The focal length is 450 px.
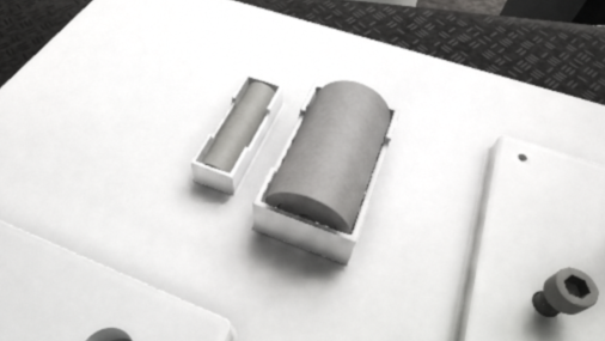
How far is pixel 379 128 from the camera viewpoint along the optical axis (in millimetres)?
175

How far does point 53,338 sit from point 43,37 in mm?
175

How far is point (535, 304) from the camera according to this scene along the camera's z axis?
0.520 feet

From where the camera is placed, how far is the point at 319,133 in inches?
6.46

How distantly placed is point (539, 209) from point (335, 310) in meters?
0.09

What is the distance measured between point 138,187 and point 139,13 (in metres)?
0.11

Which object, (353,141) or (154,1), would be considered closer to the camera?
(353,141)

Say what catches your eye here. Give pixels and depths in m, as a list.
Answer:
- slim grey cylinder (232, 147): 0.180 m
- small grey bolt (578, 286): 0.148 m
- large grey cylinder (322, 164): 0.155 m

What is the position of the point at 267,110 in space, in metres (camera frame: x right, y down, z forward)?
(-0.016, -0.026, 0.194)

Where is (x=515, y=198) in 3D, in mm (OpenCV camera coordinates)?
(84, 11, 182)

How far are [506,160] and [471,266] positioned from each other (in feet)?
0.17

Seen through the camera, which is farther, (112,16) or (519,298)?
(112,16)

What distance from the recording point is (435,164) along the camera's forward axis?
0.20 m

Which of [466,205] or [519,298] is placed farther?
[466,205]

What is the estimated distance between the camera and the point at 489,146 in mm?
207

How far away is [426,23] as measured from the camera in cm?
26.6

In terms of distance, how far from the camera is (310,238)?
0.538 feet

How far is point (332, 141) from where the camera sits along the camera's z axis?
0.16 meters
